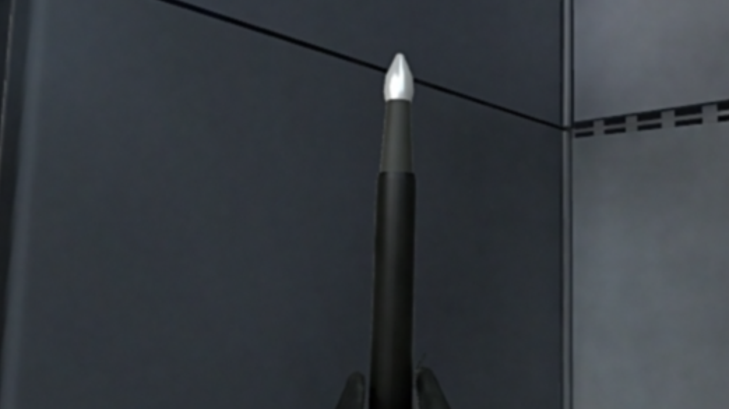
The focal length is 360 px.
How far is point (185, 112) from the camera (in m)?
0.130
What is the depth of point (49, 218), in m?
0.106
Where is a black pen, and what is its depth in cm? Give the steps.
Location: (400, 344)
Opposite edges: (371, 338), (413, 339)
Size in the image = √((413 - 371)² + (339 - 338)²) = 42 px
Actual size ≈ 1.0 cm
Distance from the camera = focal length × actual size / size in the image = 360 × 1.0 / 42 = 8.6 cm
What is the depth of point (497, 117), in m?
0.260
